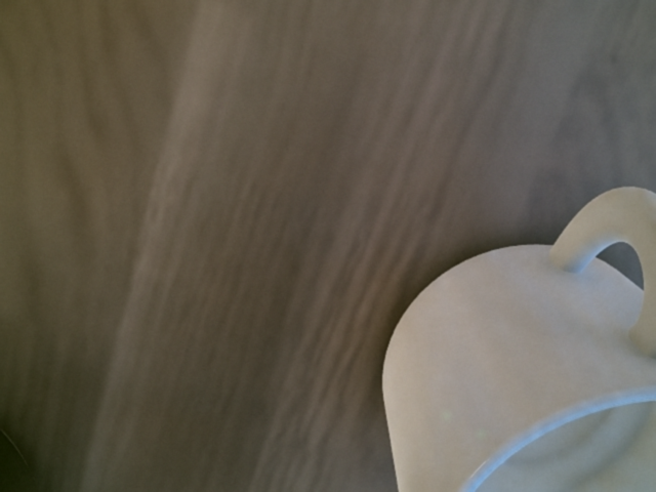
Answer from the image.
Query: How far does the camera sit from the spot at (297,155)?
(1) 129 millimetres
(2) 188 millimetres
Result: (2)
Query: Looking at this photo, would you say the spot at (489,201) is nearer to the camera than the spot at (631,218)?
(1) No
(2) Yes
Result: (1)
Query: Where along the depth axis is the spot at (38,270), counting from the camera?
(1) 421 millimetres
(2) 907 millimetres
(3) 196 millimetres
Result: (3)
